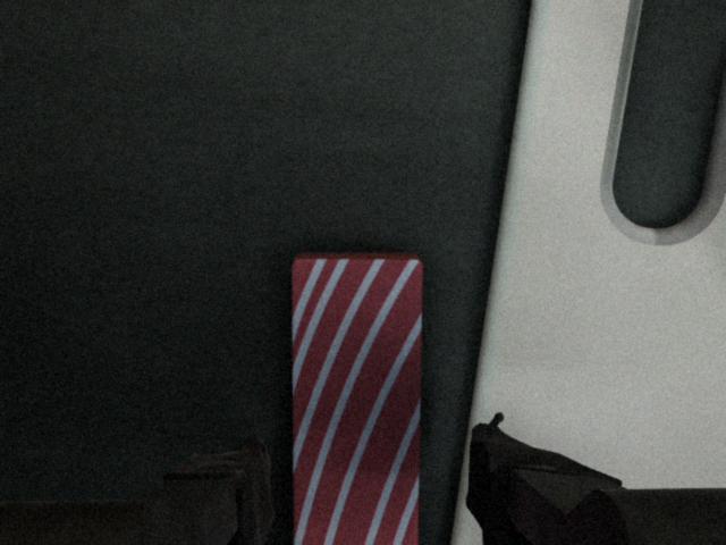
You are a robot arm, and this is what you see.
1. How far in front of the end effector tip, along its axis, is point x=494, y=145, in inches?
0.7
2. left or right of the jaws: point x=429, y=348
right
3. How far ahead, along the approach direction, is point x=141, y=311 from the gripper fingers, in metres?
0.016
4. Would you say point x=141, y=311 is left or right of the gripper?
left
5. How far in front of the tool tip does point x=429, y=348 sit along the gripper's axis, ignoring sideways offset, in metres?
0.017
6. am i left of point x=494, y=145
Yes
